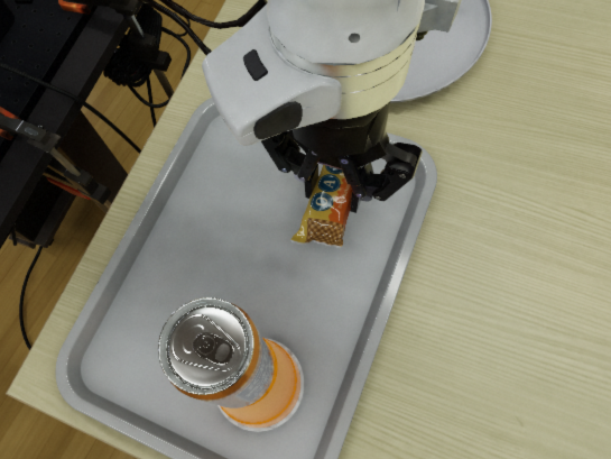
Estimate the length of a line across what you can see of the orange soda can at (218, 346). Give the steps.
Real span ≈ 5.5 cm
Endpoints: (201, 400), (233, 304)
Apparent span = √((233 − 201)² + (400 − 304)²) = 101 px
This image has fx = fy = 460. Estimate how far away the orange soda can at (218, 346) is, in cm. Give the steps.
Depth = focal length × real span / apparent span = 460 × 5.5 / 101 = 25.0 cm
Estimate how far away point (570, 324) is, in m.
0.453
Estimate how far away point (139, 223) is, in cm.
52.5
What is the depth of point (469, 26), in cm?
58.8
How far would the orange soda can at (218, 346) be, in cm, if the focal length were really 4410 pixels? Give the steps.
Depth = focal length × real span / apparent span = 4410 × 5.5 / 101 = 240.1 cm
